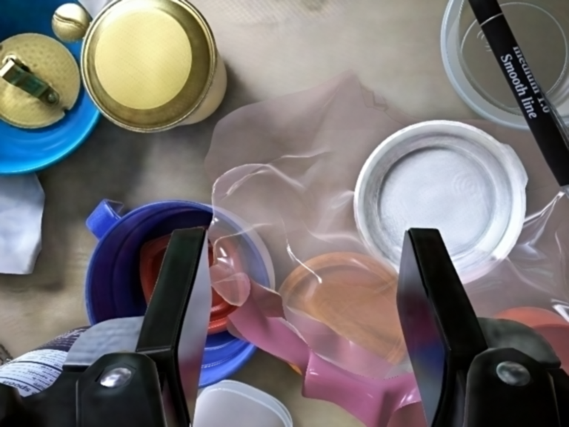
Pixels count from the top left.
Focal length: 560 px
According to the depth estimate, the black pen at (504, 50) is 25.6cm from the camera.
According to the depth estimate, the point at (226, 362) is 33.4cm from the camera.
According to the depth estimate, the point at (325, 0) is 34.3cm from the camera.
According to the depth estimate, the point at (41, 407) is 8.3cm from the camera.
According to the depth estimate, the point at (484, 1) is 25.6cm from the camera.
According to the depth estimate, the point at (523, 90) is 25.7cm from the camera.
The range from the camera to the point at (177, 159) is 36.2cm.
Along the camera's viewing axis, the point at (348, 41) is 34.3cm out.
